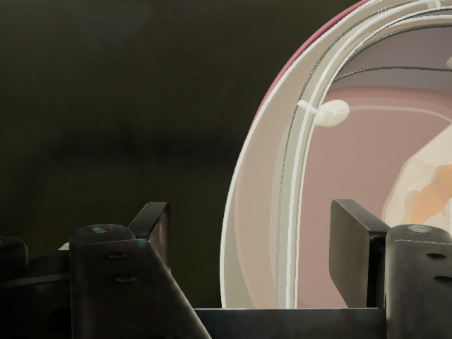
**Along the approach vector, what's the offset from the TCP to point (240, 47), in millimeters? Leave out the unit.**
76

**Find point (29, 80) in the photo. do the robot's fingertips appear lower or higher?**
lower

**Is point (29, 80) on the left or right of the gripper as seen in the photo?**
left

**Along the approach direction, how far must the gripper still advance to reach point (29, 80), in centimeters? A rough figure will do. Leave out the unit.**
6

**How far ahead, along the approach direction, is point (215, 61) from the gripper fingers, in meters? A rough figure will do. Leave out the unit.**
0.07

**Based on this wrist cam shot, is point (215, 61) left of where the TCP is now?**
yes

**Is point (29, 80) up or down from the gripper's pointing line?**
up

